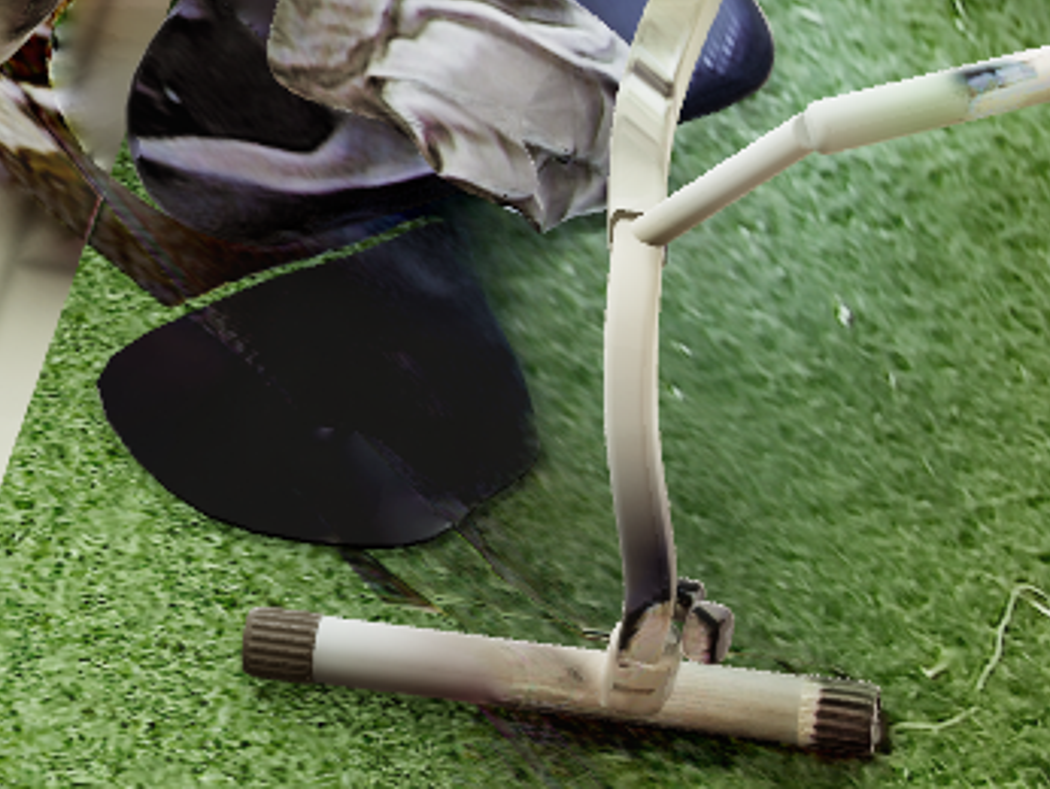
Query: Give your best guess for how wide the floor mat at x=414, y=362 is. In feet, please. Digits only.
Result: 0.9
